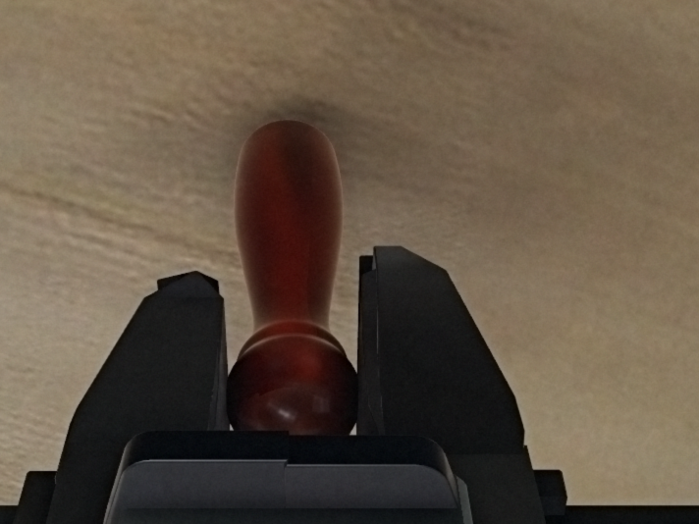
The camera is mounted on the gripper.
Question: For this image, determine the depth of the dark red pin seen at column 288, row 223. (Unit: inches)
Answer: 6.8 in.

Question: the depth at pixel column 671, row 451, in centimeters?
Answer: 26.6 cm.

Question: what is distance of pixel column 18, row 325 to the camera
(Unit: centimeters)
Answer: 23.7 cm.

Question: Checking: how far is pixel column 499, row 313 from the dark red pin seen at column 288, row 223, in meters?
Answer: 0.082 m.

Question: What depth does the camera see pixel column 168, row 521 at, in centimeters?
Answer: 8.4 cm.

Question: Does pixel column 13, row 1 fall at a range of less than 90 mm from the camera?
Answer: No.

